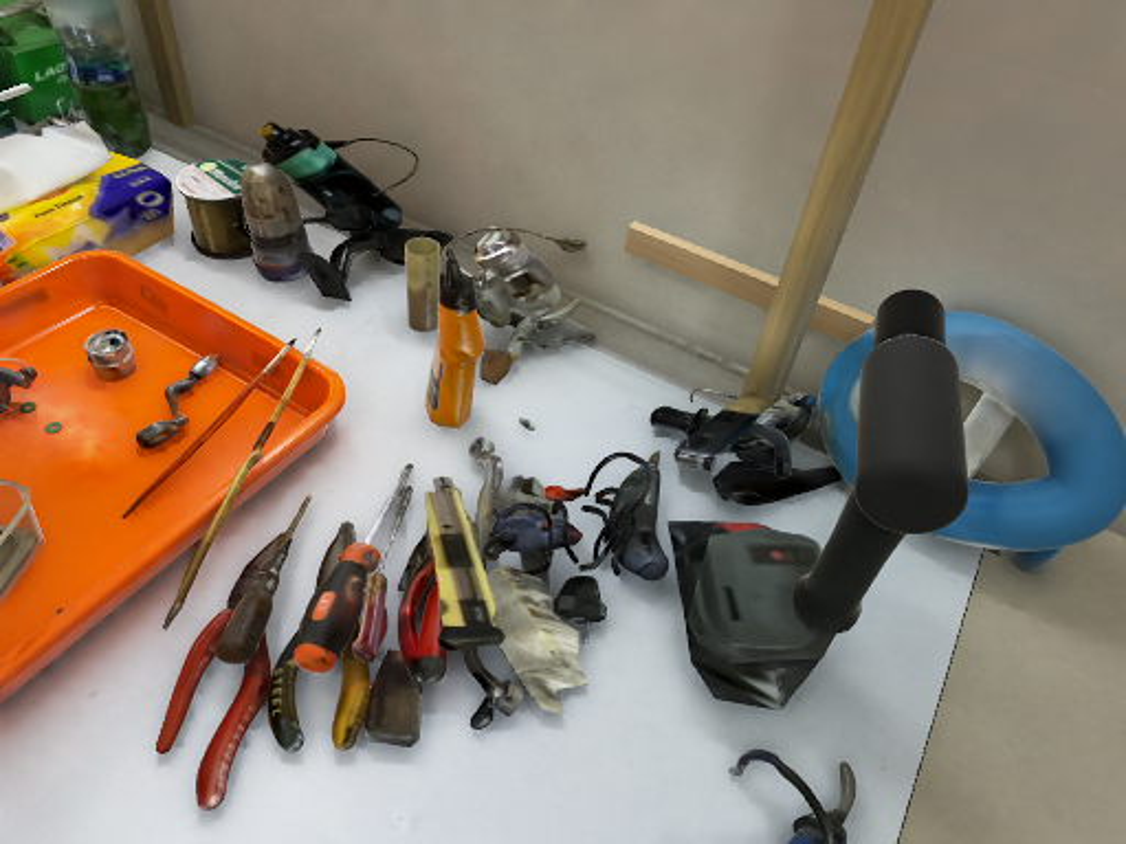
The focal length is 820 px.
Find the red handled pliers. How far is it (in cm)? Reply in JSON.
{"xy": [229, 741], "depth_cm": 45.5}
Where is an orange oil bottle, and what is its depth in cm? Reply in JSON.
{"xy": [440, 396], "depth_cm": 63.8}
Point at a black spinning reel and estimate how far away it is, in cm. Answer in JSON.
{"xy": [346, 185], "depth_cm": 72.8}
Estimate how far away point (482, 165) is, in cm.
78.3
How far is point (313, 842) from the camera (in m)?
0.434
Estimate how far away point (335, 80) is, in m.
0.820
